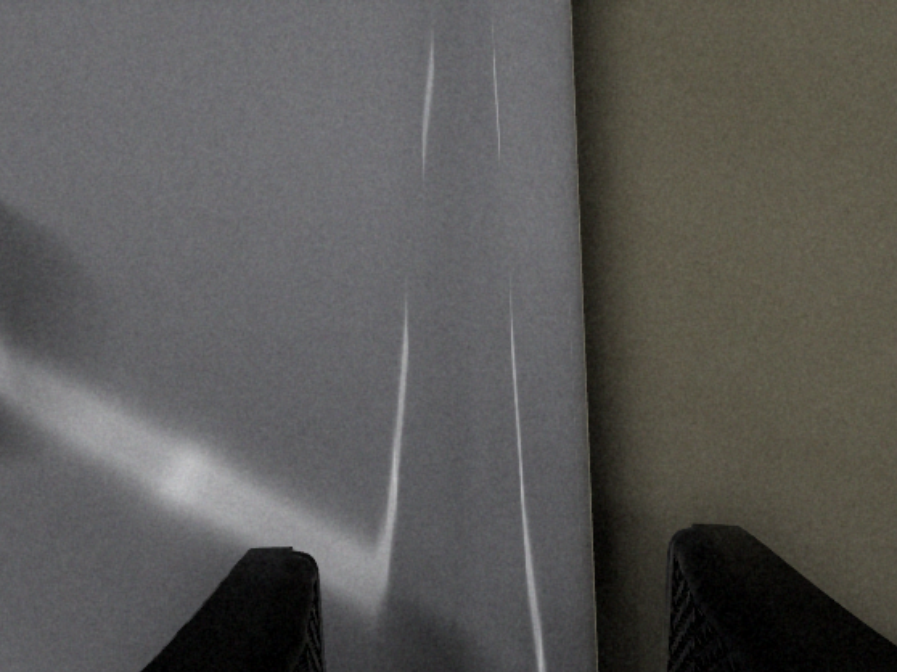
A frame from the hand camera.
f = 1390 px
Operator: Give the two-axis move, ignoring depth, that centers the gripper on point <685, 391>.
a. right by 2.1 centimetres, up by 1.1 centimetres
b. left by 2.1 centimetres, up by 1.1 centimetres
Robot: a. right by 2.1 centimetres, up by 1.1 centimetres
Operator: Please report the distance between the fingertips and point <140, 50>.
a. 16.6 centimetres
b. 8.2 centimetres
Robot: b. 8.2 centimetres
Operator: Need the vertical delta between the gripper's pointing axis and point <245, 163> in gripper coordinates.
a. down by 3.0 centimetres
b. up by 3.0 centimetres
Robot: b. up by 3.0 centimetres
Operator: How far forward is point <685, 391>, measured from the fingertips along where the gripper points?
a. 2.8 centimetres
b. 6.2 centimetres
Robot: a. 2.8 centimetres
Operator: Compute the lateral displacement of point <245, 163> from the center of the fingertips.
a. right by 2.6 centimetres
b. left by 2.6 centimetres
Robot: b. left by 2.6 centimetres
